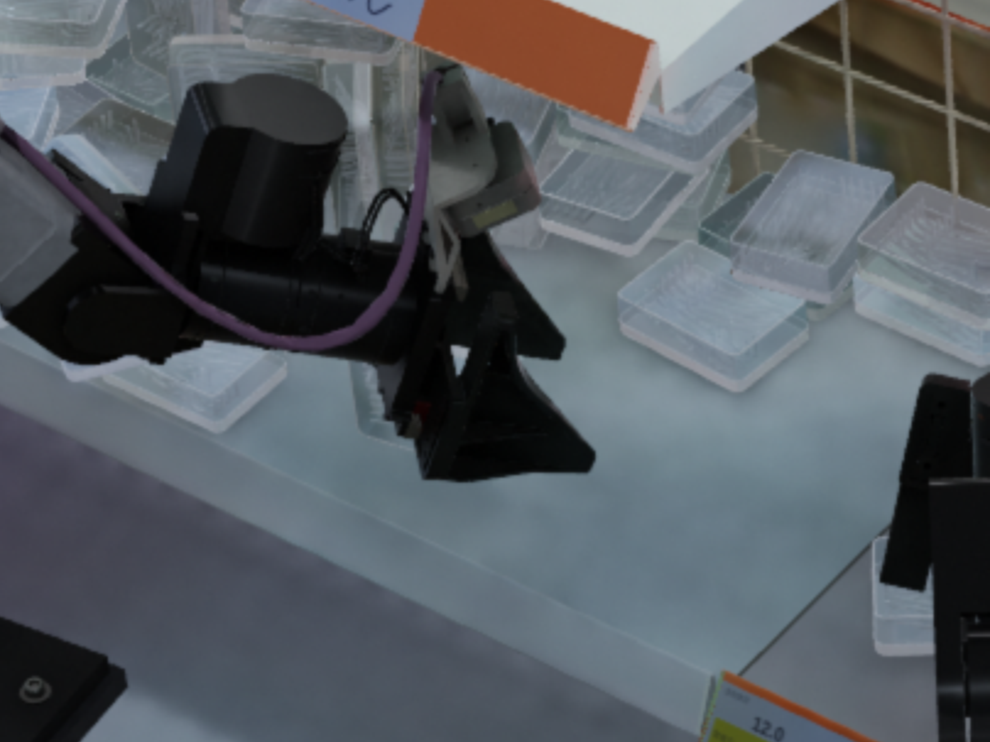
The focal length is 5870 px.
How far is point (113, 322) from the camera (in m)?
2.663
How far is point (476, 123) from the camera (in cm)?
267.7
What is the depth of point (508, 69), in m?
2.544
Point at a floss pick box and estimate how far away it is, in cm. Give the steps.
Position in the image: (721, 341)
Opposite edges: (638, 276), (786, 355)
Size in pixels = sqrt((786 - 638)^2 + (355 - 276)^2) = 168 px
Actual size: about 8.5 cm
Distance from the camera = focal length * actual size / size in pixels = 5870 * 8.5 / 168 = 297.0 cm
